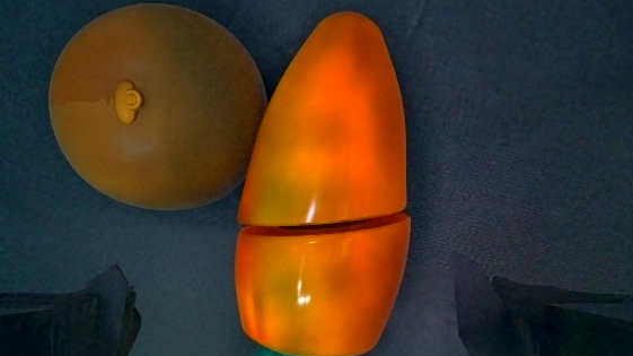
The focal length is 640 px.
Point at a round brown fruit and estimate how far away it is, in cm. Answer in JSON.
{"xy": [163, 103], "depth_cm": 12.3}
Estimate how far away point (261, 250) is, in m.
0.126
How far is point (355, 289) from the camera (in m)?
0.124
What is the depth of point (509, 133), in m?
0.155
